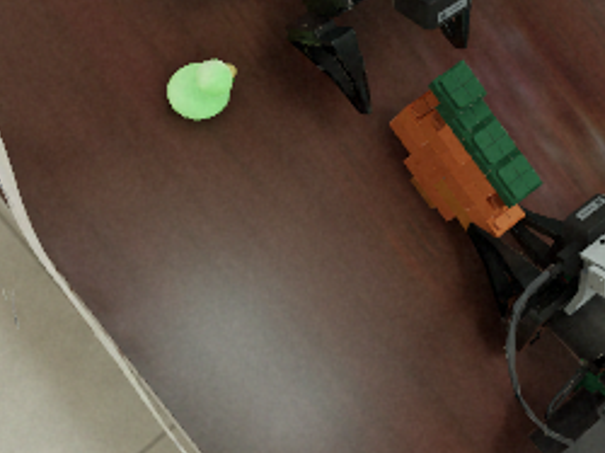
the green toy duck est. width (inches) ... 1.8
the green toy block seen at (461,90) z-depth (inches) ... 27.0
3D distance between the green toy block seen at (461,90) and the green toy duck seen at (202,83) (inches) ... 7.8
the green toy duck depth value (inches) ... 28.6
